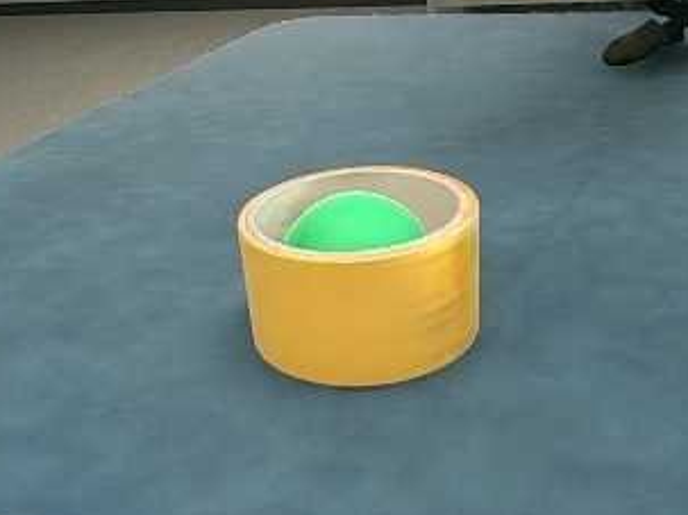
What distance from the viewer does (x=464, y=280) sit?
12.86 inches

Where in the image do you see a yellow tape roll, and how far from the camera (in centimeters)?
(434, 316), 32.0 centimeters

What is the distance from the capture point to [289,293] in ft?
1.03

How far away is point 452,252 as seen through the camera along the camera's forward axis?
31.6cm

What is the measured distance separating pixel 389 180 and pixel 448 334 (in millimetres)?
79

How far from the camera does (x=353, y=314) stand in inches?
12.22

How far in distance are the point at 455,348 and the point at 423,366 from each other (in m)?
0.01

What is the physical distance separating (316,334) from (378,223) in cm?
4.5

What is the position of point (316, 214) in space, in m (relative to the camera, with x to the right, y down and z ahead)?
(-0.010, -0.016, 0.331)

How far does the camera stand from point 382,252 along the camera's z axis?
1.002 feet

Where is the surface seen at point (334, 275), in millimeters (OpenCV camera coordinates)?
(-3, 6, 305)

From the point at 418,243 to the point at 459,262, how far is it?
0.02 metres

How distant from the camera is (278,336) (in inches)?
12.95

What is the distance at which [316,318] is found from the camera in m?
0.31

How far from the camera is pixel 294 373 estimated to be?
1.087 ft
